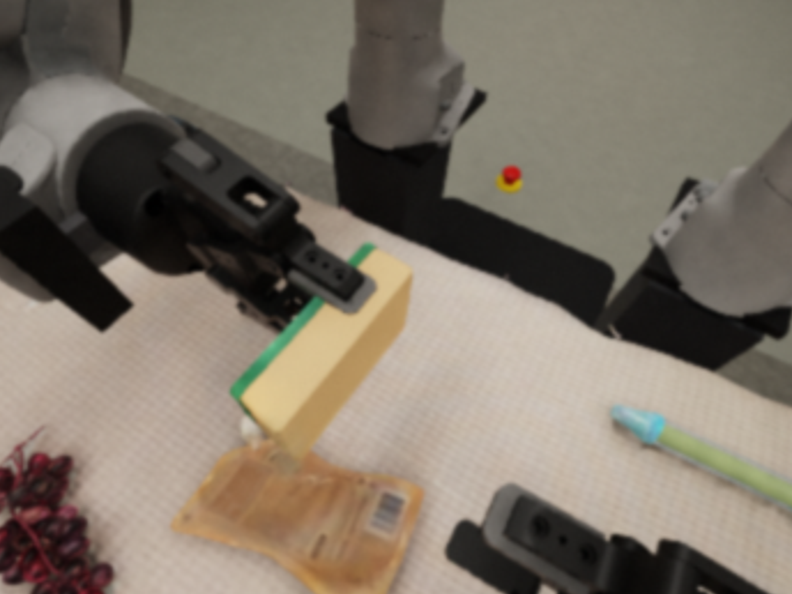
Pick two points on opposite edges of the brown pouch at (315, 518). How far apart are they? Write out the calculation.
Real size ≈ 18.6 cm
Endpoints: (214, 467), (401, 561)
Size in the image = √((401 − 214)² + (561 − 467)²) = 209 px
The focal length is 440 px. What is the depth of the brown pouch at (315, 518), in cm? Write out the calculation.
Depth = focal length × real size ÷ size in the image = 440 × 18.6 ÷ 209 = 39.2 cm
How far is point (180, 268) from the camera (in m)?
0.261
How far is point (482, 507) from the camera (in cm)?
40.2
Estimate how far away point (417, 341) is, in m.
0.485
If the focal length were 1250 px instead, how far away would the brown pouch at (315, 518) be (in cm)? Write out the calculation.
Depth = focal length × real size ÷ size in the image = 1250 × 18.6 ÷ 209 = 111.2 cm
